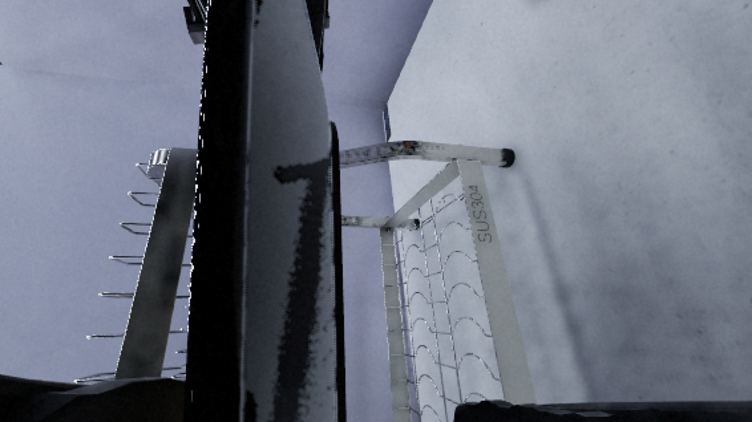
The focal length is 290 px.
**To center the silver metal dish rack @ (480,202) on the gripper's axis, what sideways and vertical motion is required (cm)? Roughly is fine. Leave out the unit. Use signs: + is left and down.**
[-13, -1]

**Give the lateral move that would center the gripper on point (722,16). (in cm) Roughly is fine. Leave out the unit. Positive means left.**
-23

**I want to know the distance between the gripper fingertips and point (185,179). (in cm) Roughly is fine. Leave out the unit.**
26

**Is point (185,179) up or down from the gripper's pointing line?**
up

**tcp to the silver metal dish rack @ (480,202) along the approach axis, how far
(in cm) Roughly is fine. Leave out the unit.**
24

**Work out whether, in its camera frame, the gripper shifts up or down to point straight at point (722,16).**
up

